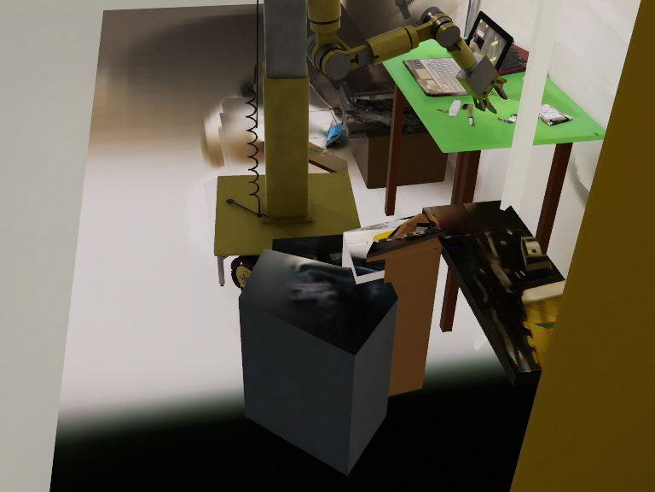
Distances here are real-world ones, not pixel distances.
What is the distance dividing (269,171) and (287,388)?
2.540 feet

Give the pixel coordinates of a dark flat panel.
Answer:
(424, 236)

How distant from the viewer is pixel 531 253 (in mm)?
1980

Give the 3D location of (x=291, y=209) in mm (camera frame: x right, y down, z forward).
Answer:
(-125, -125, 2584)

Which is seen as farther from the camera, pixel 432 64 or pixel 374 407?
pixel 432 64

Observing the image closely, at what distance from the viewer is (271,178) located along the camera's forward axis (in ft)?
8.220

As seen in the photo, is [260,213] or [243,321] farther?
[260,213]

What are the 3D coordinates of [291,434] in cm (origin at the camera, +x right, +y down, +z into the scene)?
(-10.4, 53.9, 215.6)

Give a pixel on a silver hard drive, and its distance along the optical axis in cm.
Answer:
(552, 114), 226.6 cm

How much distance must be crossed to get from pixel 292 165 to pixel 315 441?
2.952 feet

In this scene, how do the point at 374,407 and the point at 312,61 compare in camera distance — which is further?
the point at 374,407

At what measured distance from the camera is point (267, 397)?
2.136 metres

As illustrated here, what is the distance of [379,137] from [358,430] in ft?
4.877

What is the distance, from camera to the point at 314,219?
2.624m

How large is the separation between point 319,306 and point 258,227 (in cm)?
67.8

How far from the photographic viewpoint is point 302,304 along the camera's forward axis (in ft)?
6.471

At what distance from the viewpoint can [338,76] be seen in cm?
190.7

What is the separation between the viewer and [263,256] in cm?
213.8

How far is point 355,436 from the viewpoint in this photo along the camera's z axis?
6.684 feet
